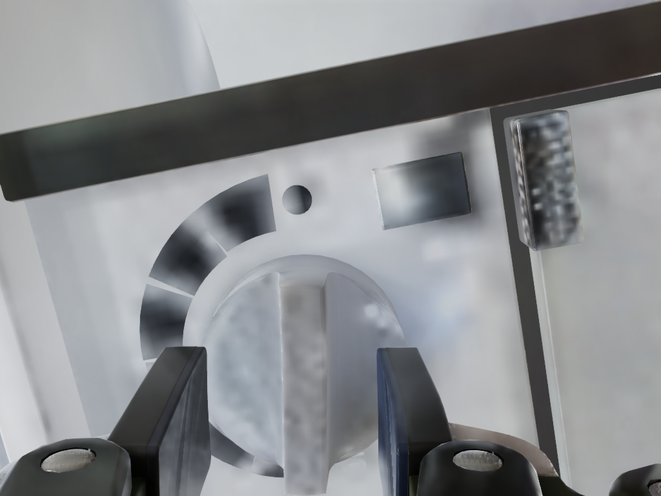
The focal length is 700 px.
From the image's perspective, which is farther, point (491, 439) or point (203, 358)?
point (203, 358)

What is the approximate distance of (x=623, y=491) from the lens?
0.064 meters

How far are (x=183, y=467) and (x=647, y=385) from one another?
0.327 feet

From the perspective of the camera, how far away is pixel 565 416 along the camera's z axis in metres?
0.148

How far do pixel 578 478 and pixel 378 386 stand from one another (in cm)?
6.4

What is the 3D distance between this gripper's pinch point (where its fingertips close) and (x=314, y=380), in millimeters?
5

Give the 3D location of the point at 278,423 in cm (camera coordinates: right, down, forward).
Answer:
(-1.0, 3.4, 13.4)

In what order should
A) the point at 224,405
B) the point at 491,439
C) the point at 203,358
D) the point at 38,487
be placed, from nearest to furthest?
the point at 38,487
the point at 491,439
the point at 203,358
the point at 224,405

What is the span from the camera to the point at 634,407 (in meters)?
0.147

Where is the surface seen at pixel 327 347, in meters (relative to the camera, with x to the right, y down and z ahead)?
(-0.001, 0.018, 0.124)

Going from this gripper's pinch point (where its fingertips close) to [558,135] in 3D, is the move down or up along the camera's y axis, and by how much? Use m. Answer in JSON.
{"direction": "up", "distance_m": 0.048}

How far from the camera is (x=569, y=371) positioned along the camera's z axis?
145 mm

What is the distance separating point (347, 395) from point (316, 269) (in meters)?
0.026

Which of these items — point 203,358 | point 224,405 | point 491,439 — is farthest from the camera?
point 224,405

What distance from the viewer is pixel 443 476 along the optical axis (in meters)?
0.068

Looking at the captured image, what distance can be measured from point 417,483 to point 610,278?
0.082 m

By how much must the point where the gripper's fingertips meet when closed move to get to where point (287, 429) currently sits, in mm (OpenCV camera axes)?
(-2, 5, 5)

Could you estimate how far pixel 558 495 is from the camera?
0.244 ft

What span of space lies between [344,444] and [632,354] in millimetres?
63

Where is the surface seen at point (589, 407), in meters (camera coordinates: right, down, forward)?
(0.054, 0.034, 0.147)

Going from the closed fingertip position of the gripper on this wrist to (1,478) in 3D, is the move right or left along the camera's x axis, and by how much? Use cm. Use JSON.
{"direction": "left", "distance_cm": 3.2}

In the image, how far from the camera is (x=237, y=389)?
0.133 metres

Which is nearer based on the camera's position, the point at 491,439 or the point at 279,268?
the point at 491,439

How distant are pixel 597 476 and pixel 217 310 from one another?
89 mm

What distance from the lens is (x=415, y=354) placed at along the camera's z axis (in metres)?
0.110

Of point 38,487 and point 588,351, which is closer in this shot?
point 38,487

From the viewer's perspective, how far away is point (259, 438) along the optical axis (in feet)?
0.444
